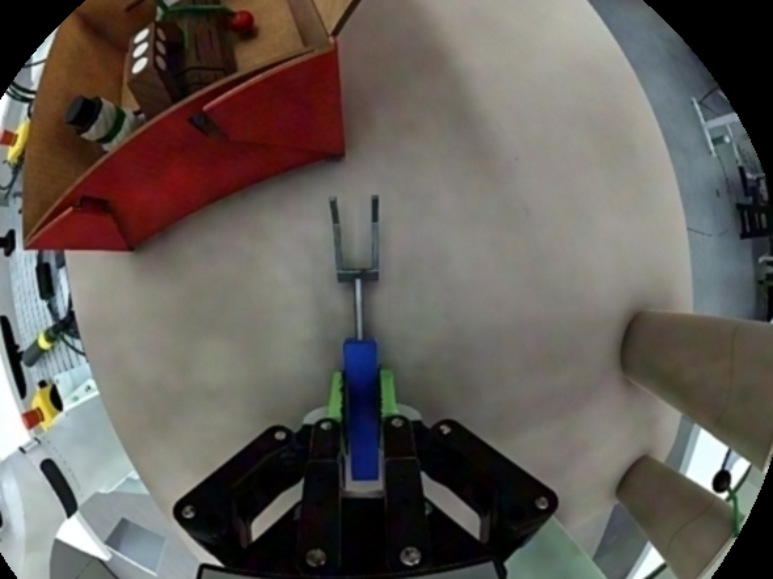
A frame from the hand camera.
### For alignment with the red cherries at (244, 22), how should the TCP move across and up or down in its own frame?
0.082 metres left / 0.241 metres up

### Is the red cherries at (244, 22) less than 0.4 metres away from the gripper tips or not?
yes

